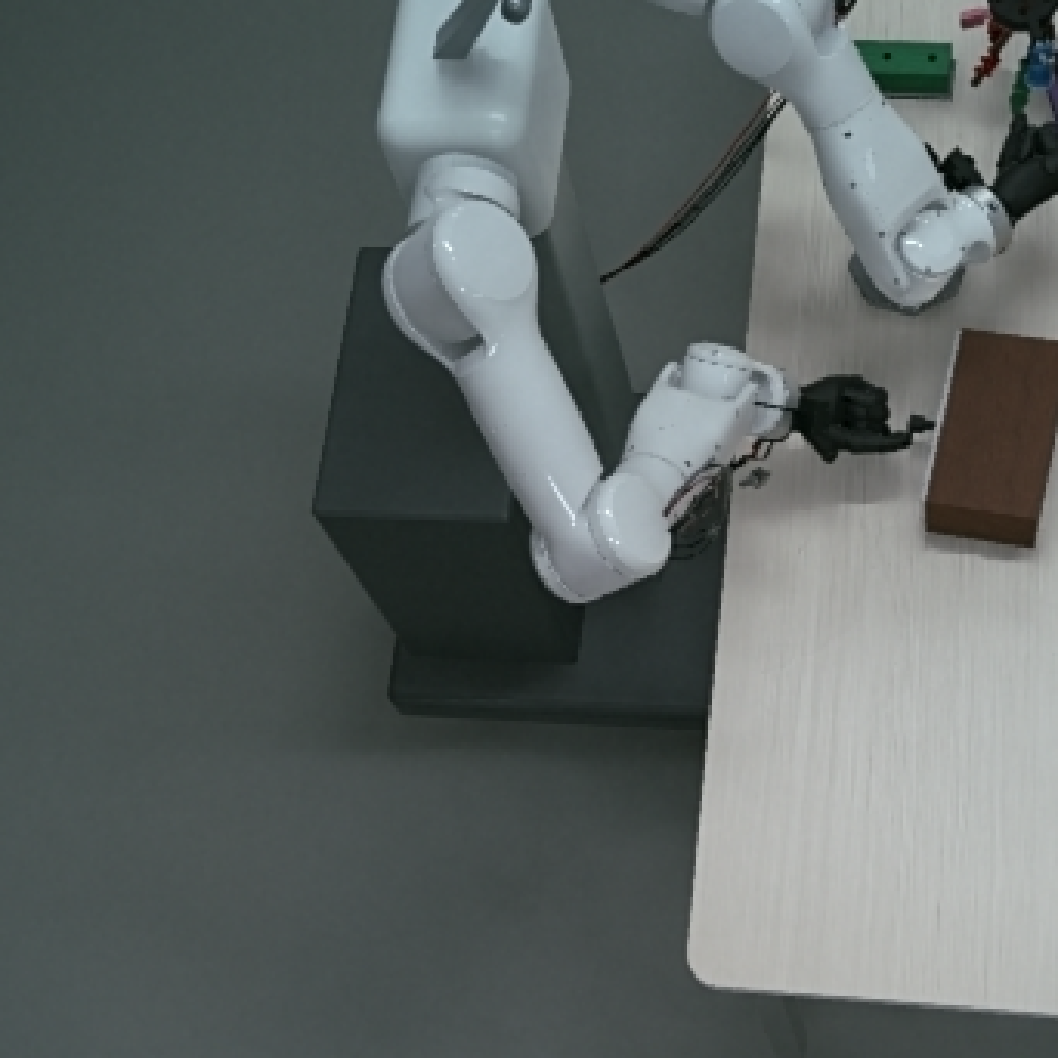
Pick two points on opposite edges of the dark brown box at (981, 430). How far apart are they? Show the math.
Real size ≈ 23.7 cm
Endpoints: (961, 537), (1000, 334)
Size in the image = √((1000 - 961)² + (537 - 334)²) = 207 px
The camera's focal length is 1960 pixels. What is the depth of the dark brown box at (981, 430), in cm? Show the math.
Distance = focal length × real size / size in the image = 1960 × 23.7 / 207 = 224.4 cm
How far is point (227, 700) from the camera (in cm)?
314.3
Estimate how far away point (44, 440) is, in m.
3.38
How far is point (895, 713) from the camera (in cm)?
217.4
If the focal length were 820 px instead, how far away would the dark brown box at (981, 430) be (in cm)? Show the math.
Distance = focal length × real size / size in the image = 820 × 23.7 / 207 = 93.9 cm
